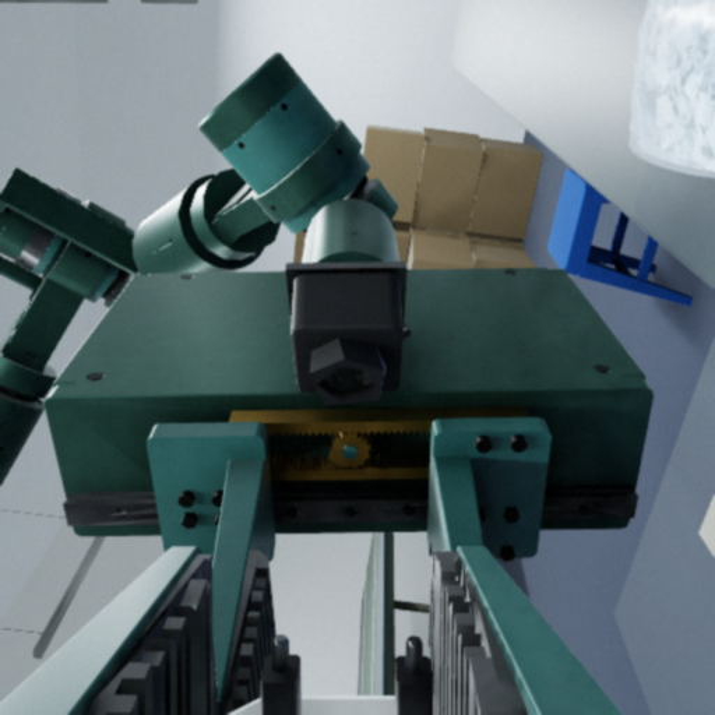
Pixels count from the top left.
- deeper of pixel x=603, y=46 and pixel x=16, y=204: pixel x=603, y=46
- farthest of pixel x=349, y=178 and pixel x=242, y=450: pixel x=349, y=178
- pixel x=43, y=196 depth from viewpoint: 517mm
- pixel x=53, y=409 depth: 181mm
